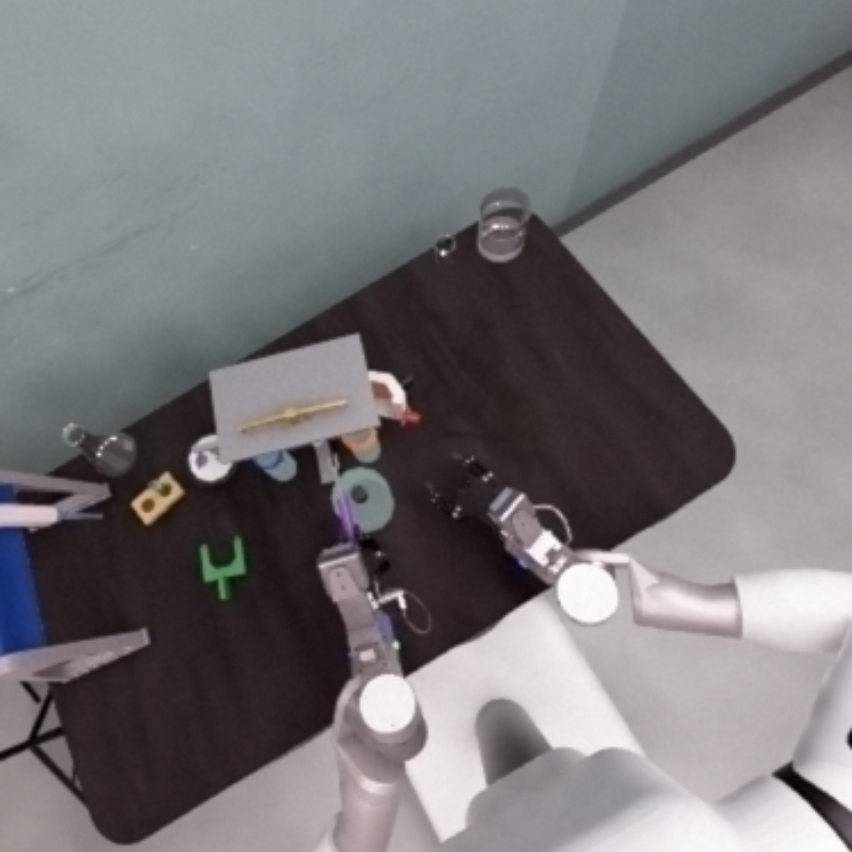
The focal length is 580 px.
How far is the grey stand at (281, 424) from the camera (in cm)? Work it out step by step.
Real size ≈ 31.8 cm
Edges: (191, 447), (403, 393)
Apparent size = sqrt((403 - 191)^2 + (447 - 393)^2) = 219 px
Depth = focal length * real size / apparent size = 580 * 31.8 / 219 = 84.2 cm
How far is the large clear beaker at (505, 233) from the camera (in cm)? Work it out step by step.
Real size ≈ 13.5 cm
Edges: (505, 184), (505, 261)
Apparent size = 261 - 184 = 77 px
Depth = focal length * real size / apparent size = 580 * 13.5 / 77 = 101.7 cm
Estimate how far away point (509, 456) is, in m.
0.993
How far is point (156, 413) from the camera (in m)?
1.120
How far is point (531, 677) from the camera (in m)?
1.323
